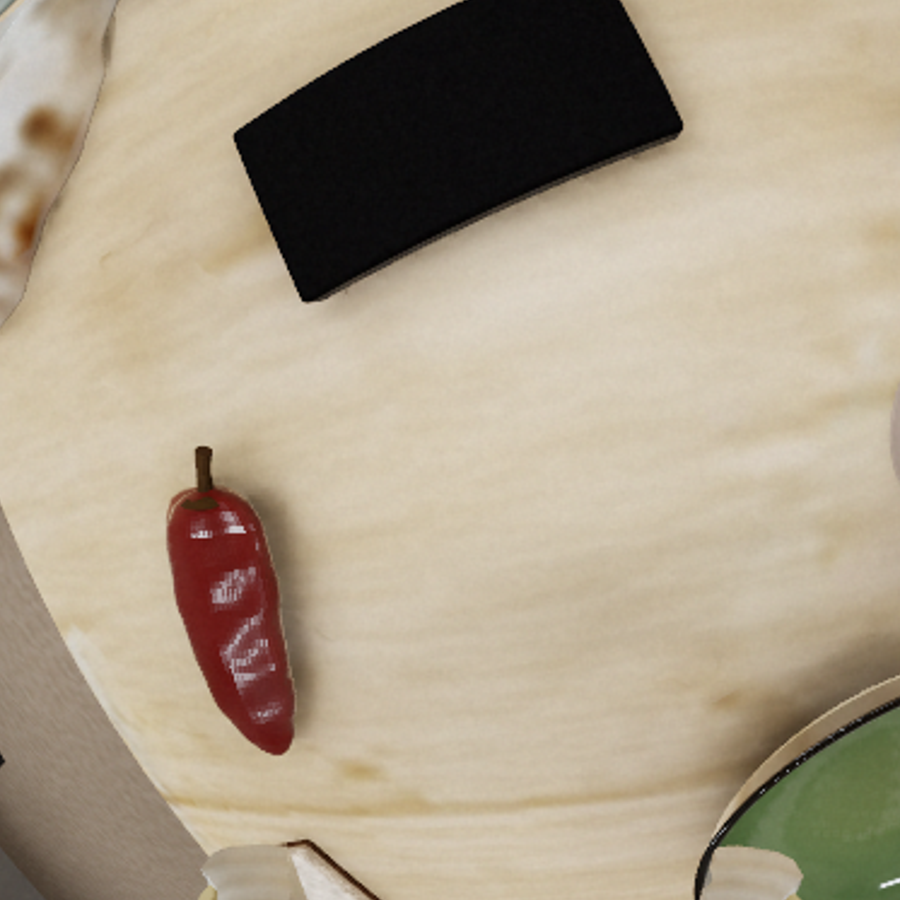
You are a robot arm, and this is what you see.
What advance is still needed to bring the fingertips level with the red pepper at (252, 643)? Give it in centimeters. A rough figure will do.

11cm

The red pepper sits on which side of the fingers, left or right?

Left

